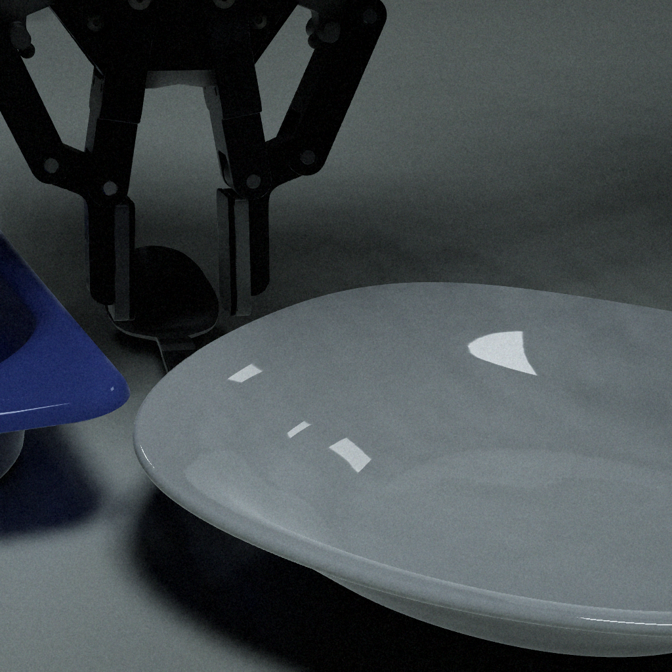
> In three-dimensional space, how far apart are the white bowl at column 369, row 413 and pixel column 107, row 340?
Roughly 5 inches.
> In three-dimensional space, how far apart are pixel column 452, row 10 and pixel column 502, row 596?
Roughly 35 inches.
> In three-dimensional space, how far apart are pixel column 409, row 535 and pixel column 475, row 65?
Roughly 24 inches.
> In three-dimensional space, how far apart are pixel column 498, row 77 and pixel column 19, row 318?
Roughly 22 inches.
